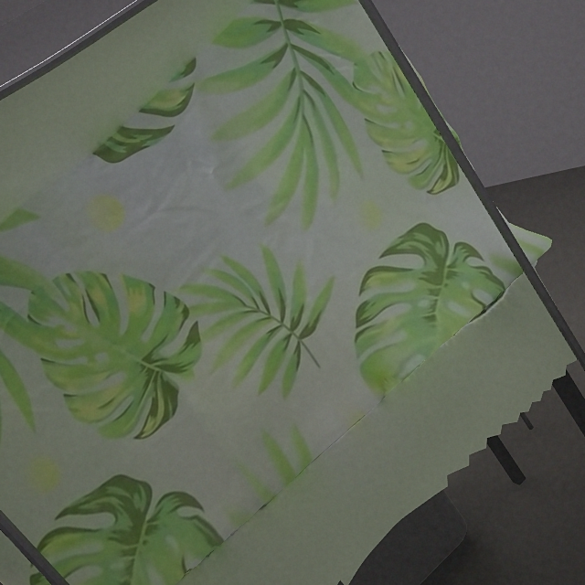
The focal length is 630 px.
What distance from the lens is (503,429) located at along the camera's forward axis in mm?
2057

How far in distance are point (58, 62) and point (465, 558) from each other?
4.984ft

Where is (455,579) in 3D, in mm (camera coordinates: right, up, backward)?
(423, -745, -1638)

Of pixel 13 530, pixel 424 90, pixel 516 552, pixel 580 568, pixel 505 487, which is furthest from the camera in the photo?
pixel 505 487

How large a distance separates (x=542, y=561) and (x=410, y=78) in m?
1.203

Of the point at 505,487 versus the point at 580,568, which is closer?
the point at 580,568

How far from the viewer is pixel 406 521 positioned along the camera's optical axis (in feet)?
5.267

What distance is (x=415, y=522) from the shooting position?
5.296 feet

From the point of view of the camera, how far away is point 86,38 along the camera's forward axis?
900 millimetres

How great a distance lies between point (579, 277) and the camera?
261.4cm

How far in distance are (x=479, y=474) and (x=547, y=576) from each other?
46.8cm

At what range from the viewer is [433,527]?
1632 millimetres

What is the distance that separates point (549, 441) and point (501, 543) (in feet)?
1.240

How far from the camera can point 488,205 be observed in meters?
1.002

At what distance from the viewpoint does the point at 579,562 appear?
1.459 meters

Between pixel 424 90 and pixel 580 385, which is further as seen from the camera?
pixel 580 385

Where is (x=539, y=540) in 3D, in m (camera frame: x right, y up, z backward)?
(0.618, -0.621, -1.581)

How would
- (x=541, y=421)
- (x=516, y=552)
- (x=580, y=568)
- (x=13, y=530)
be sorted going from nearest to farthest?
1. (x=13, y=530)
2. (x=580, y=568)
3. (x=516, y=552)
4. (x=541, y=421)

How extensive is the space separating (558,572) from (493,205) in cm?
96.5

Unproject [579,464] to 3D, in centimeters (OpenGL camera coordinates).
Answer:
(77.9, -46.9, -171.9)

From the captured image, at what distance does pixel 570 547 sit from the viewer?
150.9 centimetres

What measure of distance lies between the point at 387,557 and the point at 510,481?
0.474 meters

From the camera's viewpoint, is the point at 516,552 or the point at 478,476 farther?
the point at 478,476
